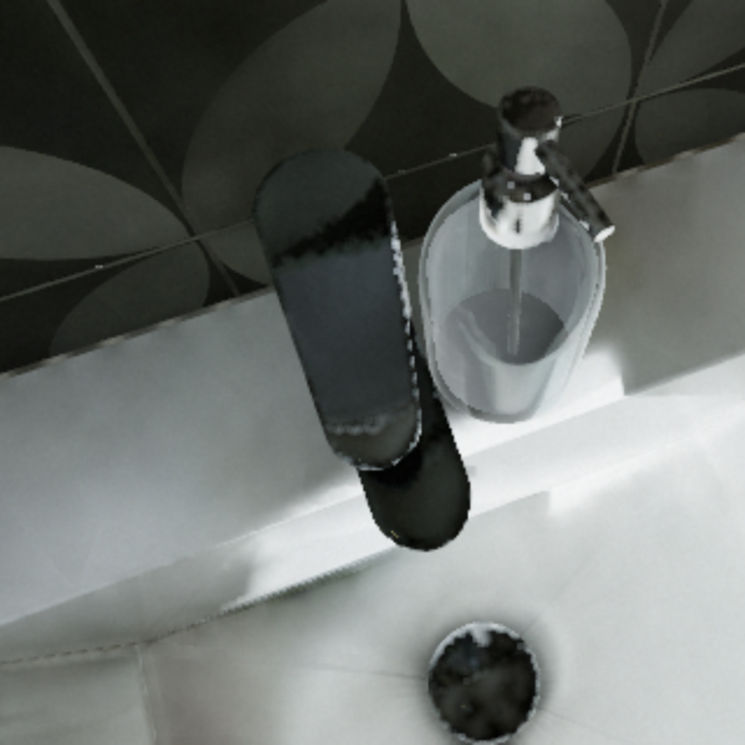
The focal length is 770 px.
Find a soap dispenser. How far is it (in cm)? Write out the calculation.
Position in the image: (485, 306)
Endpoints: (431, 225), (603, 288)
Apparent size = √((603 − 431)² + (288 − 225)²) = 183 px
Real size ≈ 7.1 cm
Distance = focal length × real size ÷ apparent size = 770 × 7.1 ÷ 183 = 29.9 cm
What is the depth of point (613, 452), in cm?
48.8
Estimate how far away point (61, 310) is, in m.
0.369
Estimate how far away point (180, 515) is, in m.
0.376
